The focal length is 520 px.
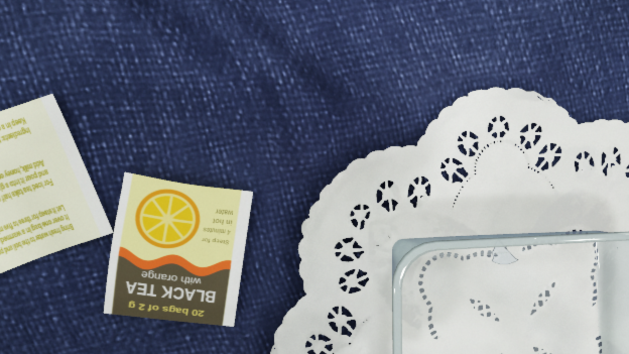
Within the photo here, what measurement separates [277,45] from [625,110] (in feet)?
0.60

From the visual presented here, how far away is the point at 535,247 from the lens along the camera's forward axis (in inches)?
10.07

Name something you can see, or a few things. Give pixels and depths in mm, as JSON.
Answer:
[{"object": "pale yellow packet", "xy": [35, 169], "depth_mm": 245}]

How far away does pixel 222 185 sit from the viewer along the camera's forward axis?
0.25m

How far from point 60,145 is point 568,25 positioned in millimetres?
246

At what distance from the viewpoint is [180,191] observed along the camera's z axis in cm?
24.7

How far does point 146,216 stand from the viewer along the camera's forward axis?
0.25 m

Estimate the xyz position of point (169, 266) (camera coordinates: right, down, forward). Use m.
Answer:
(-0.064, 0.041, 0.249)

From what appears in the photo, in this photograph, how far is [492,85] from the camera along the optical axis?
0.25 meters

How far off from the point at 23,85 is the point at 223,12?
0.09 m

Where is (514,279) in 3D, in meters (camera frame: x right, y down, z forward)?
(0.103, 0.053, 0.257)

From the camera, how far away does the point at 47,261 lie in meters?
0.25

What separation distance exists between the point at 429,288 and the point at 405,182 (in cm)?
5.5

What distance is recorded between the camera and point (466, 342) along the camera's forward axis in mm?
258

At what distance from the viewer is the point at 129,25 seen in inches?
9.66
